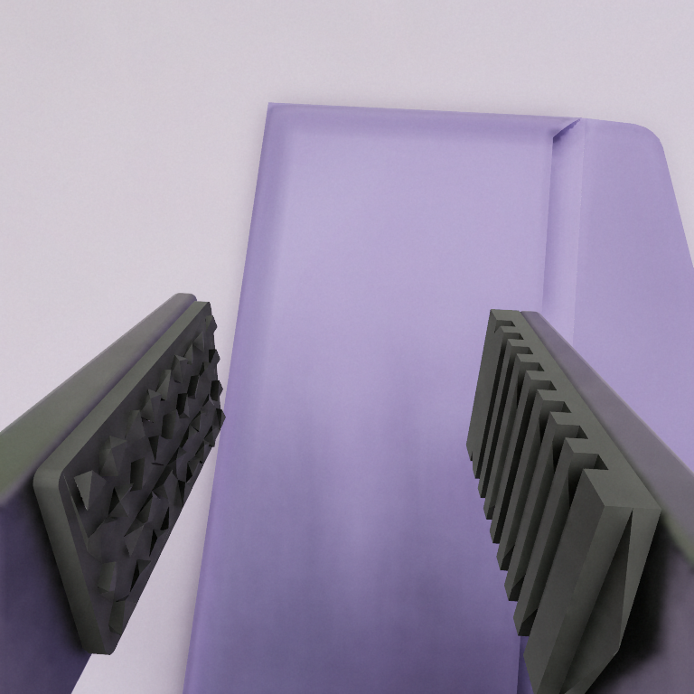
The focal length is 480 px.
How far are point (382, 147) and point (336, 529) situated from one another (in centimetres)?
12.0

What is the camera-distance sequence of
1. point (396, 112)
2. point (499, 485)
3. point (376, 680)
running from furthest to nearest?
point (396, 112) > point (376, 680) > point (499, 485)

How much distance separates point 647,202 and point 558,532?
151 mm

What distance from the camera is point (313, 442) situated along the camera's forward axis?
0.147 meters

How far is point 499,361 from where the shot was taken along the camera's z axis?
6.3cm

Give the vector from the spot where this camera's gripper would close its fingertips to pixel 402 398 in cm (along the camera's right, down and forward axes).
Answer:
(1.6, 1.1, 7.1)

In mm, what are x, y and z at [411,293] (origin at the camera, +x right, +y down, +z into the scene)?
(20, -17, 150)

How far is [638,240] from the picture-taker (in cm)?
15.5

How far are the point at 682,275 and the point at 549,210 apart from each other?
4.5cm

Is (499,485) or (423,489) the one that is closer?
(499,485)

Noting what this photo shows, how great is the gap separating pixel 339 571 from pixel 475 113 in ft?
0.505

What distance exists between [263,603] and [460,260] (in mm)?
118

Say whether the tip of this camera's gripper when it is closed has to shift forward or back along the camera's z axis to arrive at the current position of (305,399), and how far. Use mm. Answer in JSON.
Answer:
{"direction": "forward", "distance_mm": 74}

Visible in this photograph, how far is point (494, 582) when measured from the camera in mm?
136

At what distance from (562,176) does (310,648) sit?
16.6cm

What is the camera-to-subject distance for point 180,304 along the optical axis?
0.066 metres

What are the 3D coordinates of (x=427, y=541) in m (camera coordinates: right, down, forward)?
(0.023, 0.056, 0.140)

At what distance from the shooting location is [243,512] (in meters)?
0.146

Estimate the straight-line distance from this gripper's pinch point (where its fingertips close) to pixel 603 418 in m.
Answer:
0.038

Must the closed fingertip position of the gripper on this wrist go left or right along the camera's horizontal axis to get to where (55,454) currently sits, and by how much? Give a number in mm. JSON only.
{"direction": "left", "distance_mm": 24}

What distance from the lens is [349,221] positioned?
155mm

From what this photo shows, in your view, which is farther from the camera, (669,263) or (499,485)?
(669,263)

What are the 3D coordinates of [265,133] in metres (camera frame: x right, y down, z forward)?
(-0.029, -0.075, 0.171)

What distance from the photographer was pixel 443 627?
0.446 ft

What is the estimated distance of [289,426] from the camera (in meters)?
0.148

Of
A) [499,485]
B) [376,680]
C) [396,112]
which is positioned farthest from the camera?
[396,112]
